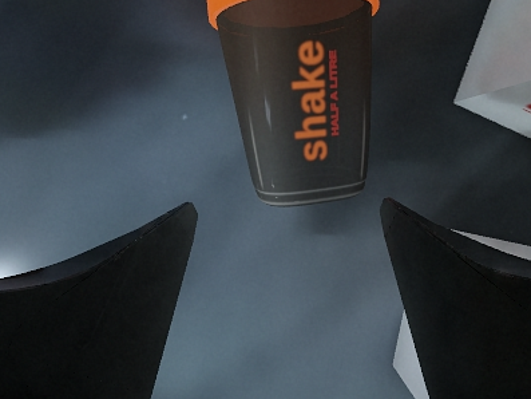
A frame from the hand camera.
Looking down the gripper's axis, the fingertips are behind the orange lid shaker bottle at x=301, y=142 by 1.8 centimetres.
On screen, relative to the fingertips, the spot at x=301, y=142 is higher.
